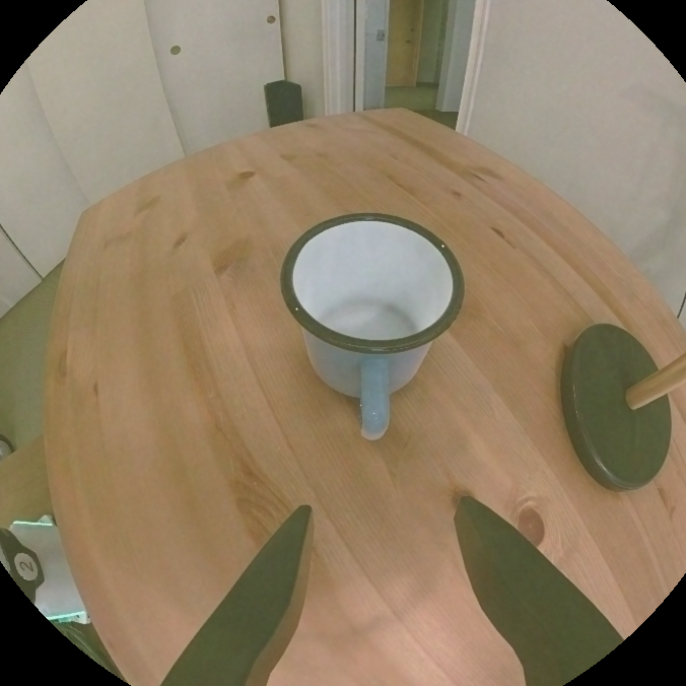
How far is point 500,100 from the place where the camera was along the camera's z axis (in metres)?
0.501

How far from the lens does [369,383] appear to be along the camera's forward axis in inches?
4.98

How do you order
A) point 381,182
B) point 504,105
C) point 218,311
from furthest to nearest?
point 504,105 > point 381,182 > point 218,311

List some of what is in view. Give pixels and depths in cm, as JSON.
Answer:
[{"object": "blue mug", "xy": [399, 301], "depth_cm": 20.8}, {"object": "mug tree", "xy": [636, 429], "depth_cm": 14.0}]

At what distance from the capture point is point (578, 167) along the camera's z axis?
0.434 metres

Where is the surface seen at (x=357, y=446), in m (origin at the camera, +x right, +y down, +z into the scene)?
(0.009, 0.064, 0.170)

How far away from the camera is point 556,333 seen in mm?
206

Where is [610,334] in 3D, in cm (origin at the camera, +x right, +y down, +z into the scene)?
(24.6, -0.4, 18.4)

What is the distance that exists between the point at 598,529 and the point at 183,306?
38.6 cm

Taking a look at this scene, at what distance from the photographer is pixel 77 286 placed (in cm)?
24.6

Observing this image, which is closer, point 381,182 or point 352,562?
point 352,562

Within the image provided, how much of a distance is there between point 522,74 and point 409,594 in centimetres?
95.6

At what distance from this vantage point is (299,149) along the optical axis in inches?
14.67

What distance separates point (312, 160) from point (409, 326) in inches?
11.69

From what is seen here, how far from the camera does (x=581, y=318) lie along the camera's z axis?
214 millimetres

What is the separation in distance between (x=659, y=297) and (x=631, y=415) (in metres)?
0.265

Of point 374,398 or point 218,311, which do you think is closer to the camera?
point 374,398

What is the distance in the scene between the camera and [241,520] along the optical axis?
14.6cm
